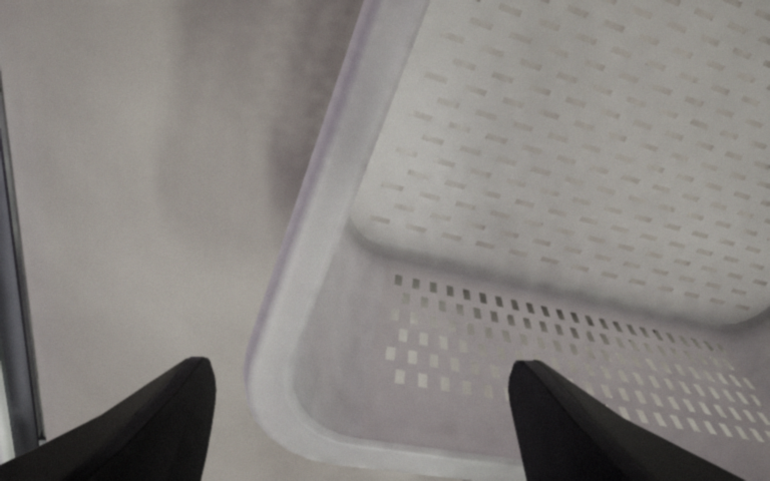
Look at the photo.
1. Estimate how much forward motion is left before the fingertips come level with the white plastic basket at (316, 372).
Approximately 6 cm.
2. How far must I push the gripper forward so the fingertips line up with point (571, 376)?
Looks like 9 cm.
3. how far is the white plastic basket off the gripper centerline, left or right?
For the white plastic basket: 2 cm to the left.
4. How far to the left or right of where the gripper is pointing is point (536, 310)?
From here, 8 cm to the right.
